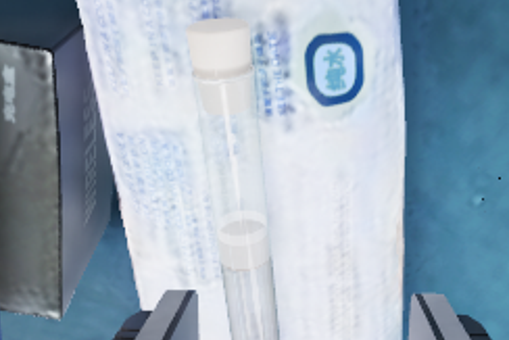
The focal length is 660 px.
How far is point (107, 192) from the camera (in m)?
0.304
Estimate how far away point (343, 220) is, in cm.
25.7
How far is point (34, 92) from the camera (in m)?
0.210
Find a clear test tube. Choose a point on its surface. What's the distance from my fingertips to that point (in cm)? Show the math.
Where the fingertips would meet: pixel (304, 337), depth: about 15.2 cm
Clear test tube: pixel (251, 324), depth: about 25.6 cm
Forward = object depth - fingertip depth = 25.6 - 15.2 = 10.4 cm
Right of the fingertips: about -2.1 cm
Down from the fingertips: about 1.3 cm
Straight-line distance = sqrt(forward^2 + right^2 + down^2) = sqrt(10.4^2 + (-2.1)^2 + 1.3^2) = 10.7 cm
